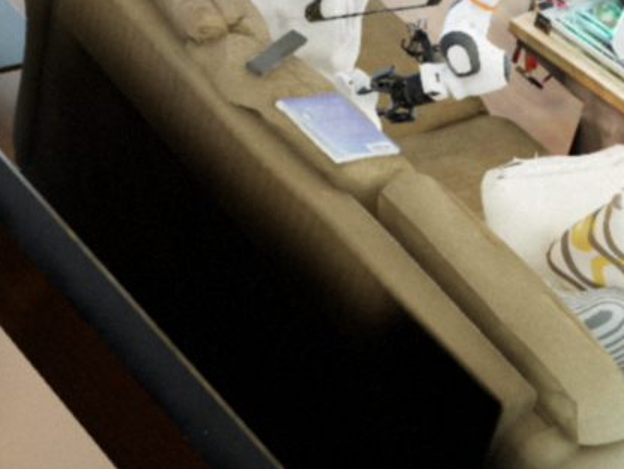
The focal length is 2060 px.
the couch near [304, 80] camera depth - 4.25 m.
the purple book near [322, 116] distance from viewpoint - 4.13 m.
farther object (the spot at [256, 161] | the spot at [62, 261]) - The spot at [62, 261].
